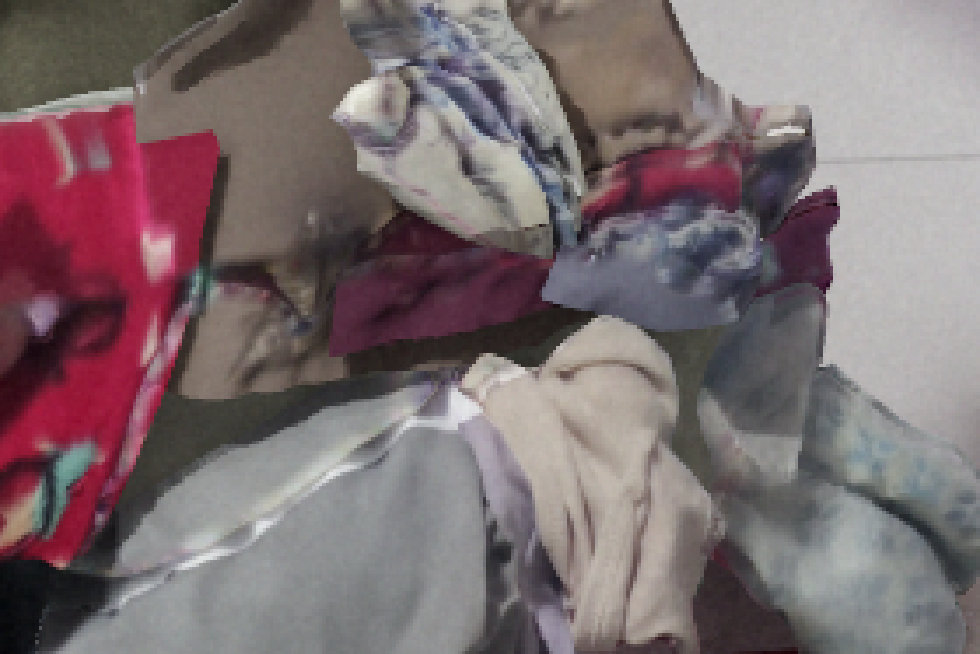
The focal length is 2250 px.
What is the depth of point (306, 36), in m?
0.978
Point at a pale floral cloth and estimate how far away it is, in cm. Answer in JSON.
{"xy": [873, 582], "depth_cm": 99.9}
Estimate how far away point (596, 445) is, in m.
0.877
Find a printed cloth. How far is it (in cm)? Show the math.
Pixel: (470, 155)
Edges: (334, 118), (514, 22)
Size in pixels = √((514 − 334)² + (118 − 22)²) = 204 px
Physical size ≈ 8.9 cm
Depth = focal length × physical size ÷ size in pixels = 2250 × 8.9 ÷ 204 = 98.2 cm
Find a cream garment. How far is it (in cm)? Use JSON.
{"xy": [614, 526], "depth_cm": 86.4}
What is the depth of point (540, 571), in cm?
86.4
